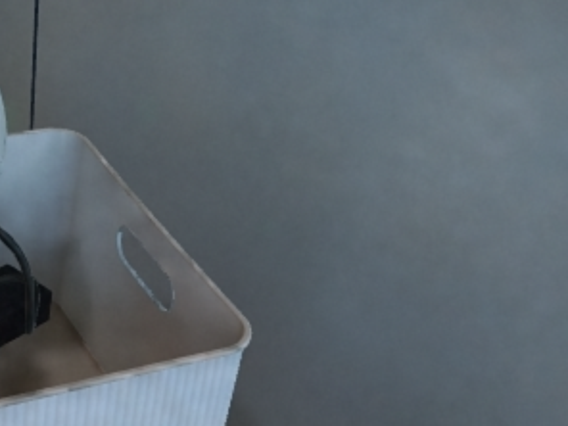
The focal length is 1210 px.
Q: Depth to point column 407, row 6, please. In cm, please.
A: approximately 96.1 centimeters
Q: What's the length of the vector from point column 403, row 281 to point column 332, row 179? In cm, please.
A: approximately 10.8 centimeters
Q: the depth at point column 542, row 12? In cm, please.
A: approximately 88.2 centimeters
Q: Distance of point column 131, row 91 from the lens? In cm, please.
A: approximately 123.1 centimeters
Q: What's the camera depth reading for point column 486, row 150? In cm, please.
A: approximately 94.8 centimeters
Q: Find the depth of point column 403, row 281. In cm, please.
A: approximately 104.5 centimeters
